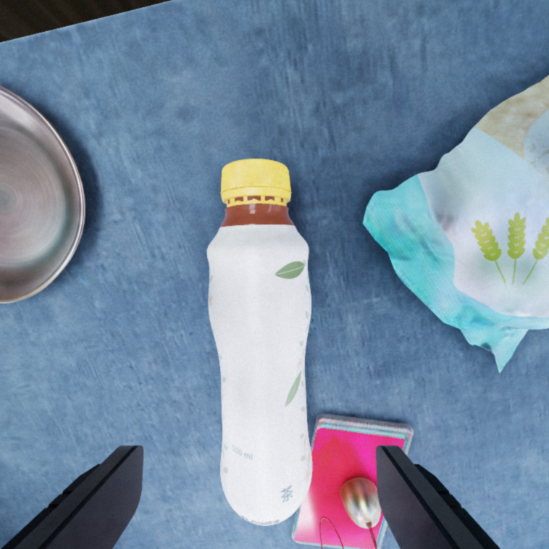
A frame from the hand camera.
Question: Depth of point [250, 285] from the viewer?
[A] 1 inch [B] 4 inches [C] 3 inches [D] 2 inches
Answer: [B]

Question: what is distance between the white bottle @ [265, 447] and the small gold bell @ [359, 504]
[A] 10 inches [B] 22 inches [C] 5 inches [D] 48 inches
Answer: [C]

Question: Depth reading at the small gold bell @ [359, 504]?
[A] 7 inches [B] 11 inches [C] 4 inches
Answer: [A]

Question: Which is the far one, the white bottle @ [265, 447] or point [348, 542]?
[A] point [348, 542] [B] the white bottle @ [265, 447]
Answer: [A]

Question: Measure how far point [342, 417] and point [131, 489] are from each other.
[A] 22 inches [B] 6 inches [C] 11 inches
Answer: [B]

